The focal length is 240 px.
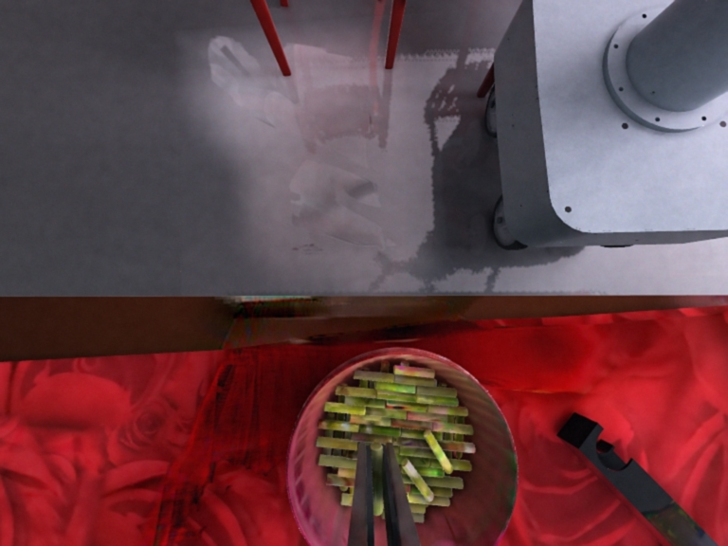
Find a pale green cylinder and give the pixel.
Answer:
[418, 483]

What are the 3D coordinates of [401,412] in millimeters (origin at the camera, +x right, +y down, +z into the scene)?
(34, 126, 215)

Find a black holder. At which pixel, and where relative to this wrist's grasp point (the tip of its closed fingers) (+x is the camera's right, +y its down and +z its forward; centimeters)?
(685, 532), offset (26.5, 9.9, 5.5)

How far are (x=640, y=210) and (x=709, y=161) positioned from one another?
0.168 m

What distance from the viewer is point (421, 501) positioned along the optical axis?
209 millimetres

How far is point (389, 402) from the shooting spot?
0.216m

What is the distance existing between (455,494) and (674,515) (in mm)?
183

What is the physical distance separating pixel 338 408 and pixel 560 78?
683 mm

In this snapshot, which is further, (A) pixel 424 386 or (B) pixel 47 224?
(B) pixel 47 224

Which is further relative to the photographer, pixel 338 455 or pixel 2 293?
pixel 2 293

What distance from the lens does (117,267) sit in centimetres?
77.5

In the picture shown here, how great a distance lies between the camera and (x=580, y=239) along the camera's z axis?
494 millimetres

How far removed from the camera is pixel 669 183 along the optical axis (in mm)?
445

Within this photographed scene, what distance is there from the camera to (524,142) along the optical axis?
0.502 meters

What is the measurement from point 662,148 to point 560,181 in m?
0.206

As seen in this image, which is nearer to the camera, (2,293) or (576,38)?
(576,38)

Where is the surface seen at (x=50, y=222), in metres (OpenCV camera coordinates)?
(-1.028, -0.166, 0.786)

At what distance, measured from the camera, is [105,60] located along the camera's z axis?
0.831 meters

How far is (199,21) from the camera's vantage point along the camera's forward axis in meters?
0.843
